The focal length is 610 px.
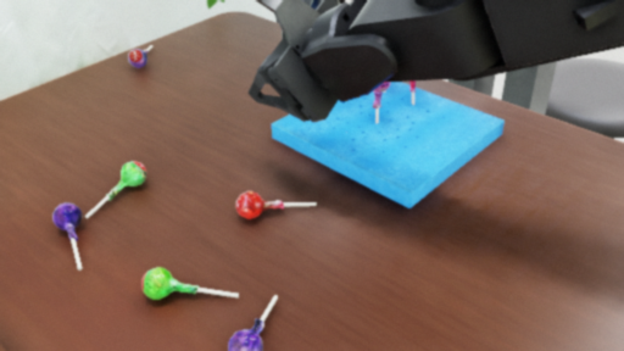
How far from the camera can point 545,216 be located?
1.916 feet

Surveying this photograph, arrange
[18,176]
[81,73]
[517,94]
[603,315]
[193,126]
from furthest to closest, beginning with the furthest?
[517,94] → [81,73] → [193,126] → [18,176] → [603,315]

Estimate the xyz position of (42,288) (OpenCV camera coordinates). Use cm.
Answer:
(-23.0, 9.6, 52.4)

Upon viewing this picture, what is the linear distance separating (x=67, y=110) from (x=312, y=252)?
0.409m

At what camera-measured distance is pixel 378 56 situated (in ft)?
1.498

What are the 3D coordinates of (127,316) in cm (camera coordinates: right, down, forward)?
(-14.9, 11.4, 49.6)

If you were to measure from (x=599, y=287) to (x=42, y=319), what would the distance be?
45.7 centimetres

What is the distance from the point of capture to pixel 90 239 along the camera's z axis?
1.880ft

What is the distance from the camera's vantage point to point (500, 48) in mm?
420

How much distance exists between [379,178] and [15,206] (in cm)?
36.6

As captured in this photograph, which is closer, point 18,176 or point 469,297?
point 469,297

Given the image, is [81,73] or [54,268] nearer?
[54,268]

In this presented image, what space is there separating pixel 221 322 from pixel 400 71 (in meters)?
0.242

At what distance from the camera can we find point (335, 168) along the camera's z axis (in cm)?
65.1

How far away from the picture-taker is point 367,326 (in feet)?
1.581

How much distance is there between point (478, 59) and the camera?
17.08 inches

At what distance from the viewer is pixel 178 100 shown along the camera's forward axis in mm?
787
